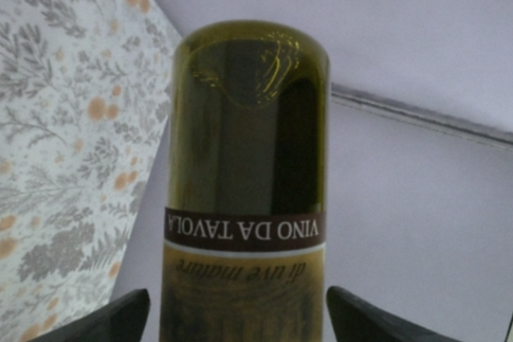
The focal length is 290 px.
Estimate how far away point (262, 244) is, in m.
0.100
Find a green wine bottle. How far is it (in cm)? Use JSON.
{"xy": [253, 286], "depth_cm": 9.9}
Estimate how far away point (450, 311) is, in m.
0.700
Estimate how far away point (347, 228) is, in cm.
73.5
